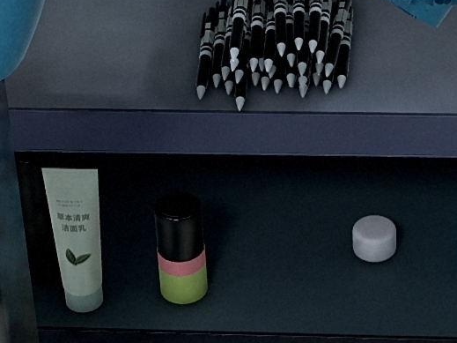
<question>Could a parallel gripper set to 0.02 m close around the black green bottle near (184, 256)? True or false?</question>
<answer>false</answer>
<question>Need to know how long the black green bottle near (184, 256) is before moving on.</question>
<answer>about 0.12 m</answer>
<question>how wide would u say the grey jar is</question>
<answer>about 0.04 m</answer>
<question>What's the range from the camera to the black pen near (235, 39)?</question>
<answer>about 2.05 m</answer>
